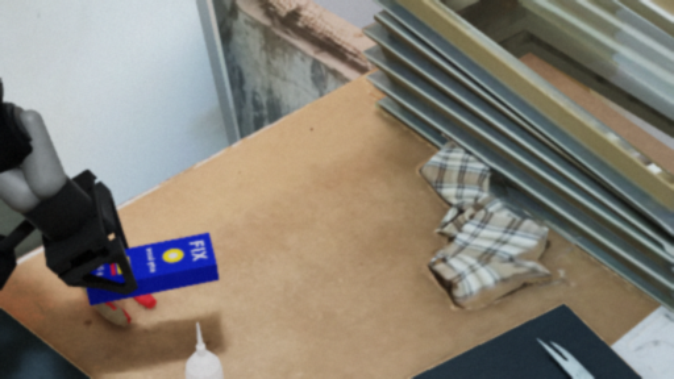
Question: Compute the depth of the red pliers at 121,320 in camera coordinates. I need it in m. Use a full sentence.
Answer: From where the picture was taken, the red pliers at 121,320 is about 1.64 metres away.

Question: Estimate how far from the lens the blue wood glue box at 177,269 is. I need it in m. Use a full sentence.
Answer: The z-distance from the camera to the blue wood glue box at 177,269 is 1.46 metres.

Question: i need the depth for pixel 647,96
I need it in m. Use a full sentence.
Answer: Pixel 647,96 is at a depth of 1.88 metres.

